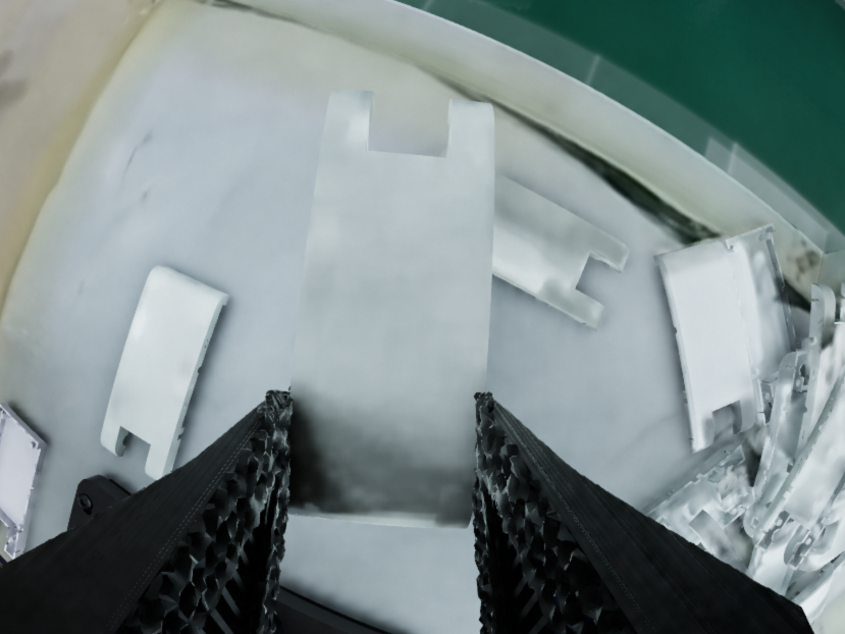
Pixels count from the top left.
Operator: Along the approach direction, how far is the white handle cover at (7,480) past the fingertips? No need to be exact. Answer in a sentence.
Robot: The along-axis distance from the fingertips to the white handle cover at (7,480) works out to 5 cm.
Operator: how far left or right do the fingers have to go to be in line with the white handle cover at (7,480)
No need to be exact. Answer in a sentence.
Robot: Measured left/right from the fingertips, the white handle cover at (7,480) sits 25 cm left.
